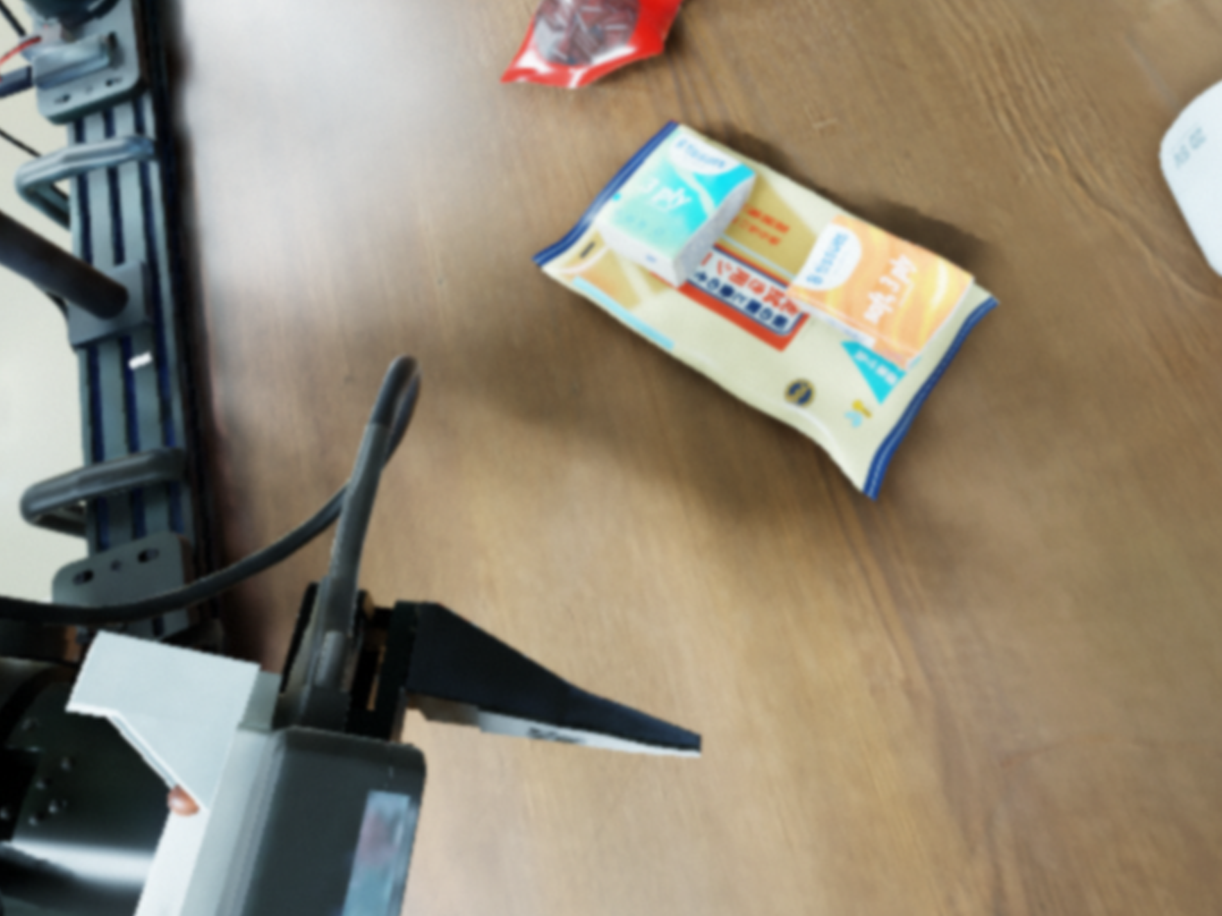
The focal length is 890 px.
- Is the green tissue pack near (647, 223)'s width bigger than 10 cm? Write 1 for yes and 0 for no.
- 0
- Compute the depth of the green tissue pack near (647, 223) in camera coordinates. Reply in plain English.
- 45.7 cm, roughly.
